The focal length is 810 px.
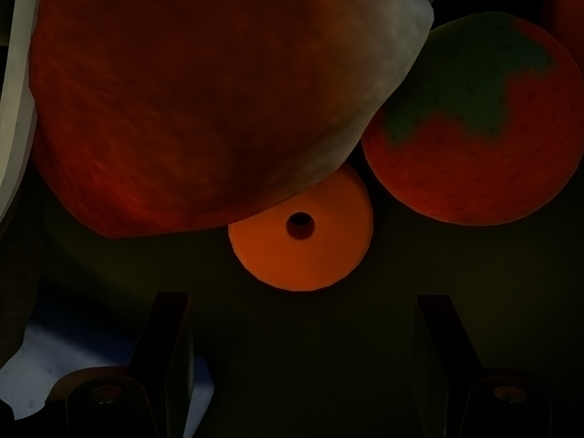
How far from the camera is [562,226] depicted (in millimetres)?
217

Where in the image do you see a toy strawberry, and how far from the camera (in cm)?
(515,89), 16.0 cm

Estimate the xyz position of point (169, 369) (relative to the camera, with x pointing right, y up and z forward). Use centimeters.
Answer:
(-2.0, -2.5, 13.4)

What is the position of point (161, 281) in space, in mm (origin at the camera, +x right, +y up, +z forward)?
(-36, -17, 221)

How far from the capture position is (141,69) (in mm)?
124

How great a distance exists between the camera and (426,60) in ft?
0.559

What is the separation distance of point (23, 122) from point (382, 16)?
0.224 ft

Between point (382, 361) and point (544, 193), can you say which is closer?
point (544, 193)

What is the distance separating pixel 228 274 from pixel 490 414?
4.55 inches

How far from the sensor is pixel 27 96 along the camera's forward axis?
14.7 centimetres

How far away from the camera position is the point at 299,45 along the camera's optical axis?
13.6 centimetres

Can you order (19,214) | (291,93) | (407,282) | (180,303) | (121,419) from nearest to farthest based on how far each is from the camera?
1. (121,419)
2. (291,93)
3. (180,303)
4. (19,214)
5. (407,282)

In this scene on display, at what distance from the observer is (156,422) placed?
0.129m

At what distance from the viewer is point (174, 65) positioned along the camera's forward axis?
124 mm

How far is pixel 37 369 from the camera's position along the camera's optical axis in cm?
20.7

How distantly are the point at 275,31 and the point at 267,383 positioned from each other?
12.6 cm

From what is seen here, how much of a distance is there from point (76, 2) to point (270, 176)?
0.158 ft

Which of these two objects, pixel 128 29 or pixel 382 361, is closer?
pixel 128 29
